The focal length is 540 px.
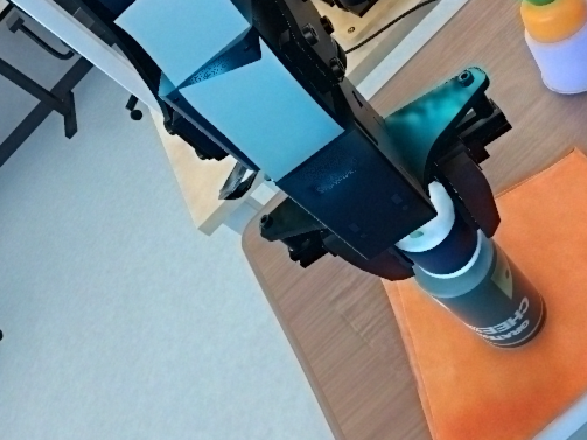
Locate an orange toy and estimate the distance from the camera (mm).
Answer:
(544, 25), 306 mm

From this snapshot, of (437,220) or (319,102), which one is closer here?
(319,102)

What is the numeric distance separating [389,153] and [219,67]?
57 mm

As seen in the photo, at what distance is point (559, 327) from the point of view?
0.278 m

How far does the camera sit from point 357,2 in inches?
21.96

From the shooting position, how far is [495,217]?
0.680 feet

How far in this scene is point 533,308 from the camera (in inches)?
10.63

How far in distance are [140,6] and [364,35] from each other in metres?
0.468

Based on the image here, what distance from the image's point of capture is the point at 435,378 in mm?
308

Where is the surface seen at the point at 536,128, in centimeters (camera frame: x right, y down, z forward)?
(16.3, -6.1, 35.1)

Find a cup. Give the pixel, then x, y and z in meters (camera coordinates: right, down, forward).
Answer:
(582, 54), at (0.178, -0.102, 0.317)

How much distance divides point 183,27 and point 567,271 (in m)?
0.252

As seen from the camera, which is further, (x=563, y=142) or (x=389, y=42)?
(x=389, y=42)

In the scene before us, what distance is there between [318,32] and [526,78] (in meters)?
0.294

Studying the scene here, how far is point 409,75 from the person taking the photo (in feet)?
1.507

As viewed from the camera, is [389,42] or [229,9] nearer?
[229,9]

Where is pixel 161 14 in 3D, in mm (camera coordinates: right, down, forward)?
(-29, -46, 117)

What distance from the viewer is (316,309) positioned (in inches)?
15.71

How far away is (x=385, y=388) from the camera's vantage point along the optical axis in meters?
0.334
